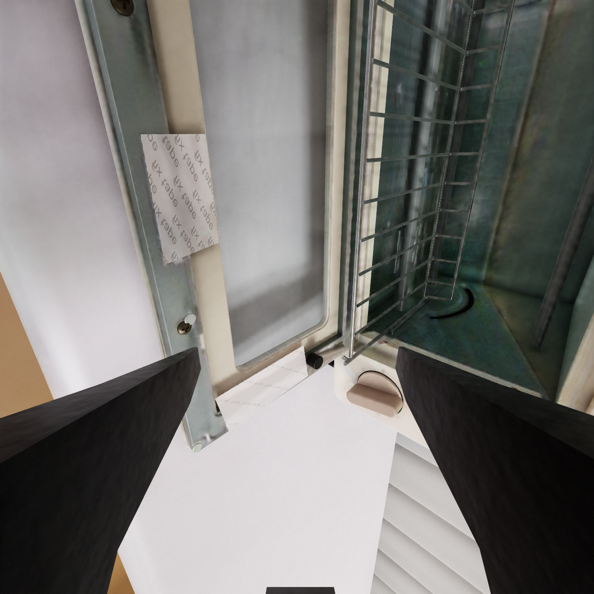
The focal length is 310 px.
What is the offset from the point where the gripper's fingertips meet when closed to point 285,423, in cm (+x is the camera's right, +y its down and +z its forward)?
(-1.2, 10.5, 19.5)

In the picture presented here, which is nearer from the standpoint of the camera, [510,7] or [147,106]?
[147,106]

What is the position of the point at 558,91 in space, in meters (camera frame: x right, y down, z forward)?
(0.228, -0.179, 0.274)

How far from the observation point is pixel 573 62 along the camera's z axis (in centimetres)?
26.3

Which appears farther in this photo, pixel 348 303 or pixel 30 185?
pixel 348 303

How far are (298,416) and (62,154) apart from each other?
28.7cm

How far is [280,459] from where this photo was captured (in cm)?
32.4

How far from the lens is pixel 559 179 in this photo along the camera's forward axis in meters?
0.292

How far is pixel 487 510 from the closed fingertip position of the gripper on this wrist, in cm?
6.9

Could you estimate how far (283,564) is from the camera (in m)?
0.401

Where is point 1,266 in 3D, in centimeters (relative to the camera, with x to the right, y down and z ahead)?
(-12.2, -1.3, 12.9)

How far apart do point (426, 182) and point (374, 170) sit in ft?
0.342

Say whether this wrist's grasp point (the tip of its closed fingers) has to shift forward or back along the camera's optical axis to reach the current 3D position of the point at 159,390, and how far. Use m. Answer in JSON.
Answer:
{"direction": "back", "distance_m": 0.029}

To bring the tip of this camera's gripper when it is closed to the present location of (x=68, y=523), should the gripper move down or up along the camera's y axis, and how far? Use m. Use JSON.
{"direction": "down", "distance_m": 0.022}

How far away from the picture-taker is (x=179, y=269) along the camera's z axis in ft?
0.463

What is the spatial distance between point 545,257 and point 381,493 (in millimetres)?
605

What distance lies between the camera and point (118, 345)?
0.166m

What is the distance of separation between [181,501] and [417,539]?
2.390 ft

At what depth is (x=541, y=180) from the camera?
301 mm

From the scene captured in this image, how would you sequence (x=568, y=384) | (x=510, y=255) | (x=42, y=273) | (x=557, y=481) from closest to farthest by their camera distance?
(x=557, y=481) < (x=42, y=273) < (x=568, y=384) < (x=510, y=255)

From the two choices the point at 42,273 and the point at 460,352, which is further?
the point at 460,352

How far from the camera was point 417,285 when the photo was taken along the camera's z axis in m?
0.356

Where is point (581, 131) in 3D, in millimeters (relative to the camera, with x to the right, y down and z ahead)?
(247, -144, 273)

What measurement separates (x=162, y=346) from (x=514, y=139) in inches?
14.21

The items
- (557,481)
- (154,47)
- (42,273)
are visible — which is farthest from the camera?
(42,273)

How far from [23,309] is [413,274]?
31.6cm

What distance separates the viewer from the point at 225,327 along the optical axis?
0.576ft
